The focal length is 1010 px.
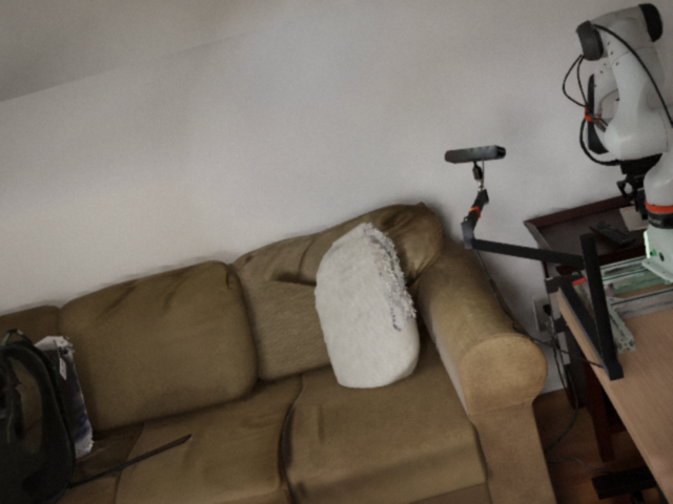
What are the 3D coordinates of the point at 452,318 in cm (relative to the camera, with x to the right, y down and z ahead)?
(30.5, 17.6, 265.0)

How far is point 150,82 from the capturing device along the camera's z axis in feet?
10.241

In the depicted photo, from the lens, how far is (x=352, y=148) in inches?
127.33

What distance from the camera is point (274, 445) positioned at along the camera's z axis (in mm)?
2683

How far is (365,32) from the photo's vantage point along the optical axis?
122.63 inches

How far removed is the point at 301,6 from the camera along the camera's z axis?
10.094ft

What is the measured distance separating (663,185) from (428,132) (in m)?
0.990

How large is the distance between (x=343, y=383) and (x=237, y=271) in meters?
0.503

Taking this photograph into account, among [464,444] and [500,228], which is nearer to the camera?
[464,444]

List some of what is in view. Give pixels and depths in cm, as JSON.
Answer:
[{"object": "black remote", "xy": [607, 233], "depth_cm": 296.8}, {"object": "throw pillow", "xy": [347, 311], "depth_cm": 289.7}]

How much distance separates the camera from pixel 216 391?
9.744ft

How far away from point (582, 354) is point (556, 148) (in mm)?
714

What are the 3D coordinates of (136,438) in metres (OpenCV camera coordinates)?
(-0.589, 0.549, 2.964)

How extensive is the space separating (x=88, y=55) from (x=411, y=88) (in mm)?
1003

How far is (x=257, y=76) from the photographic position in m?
3.137

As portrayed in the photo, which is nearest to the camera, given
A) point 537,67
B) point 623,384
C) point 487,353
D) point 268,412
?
point 623,384

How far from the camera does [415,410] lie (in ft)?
8.720
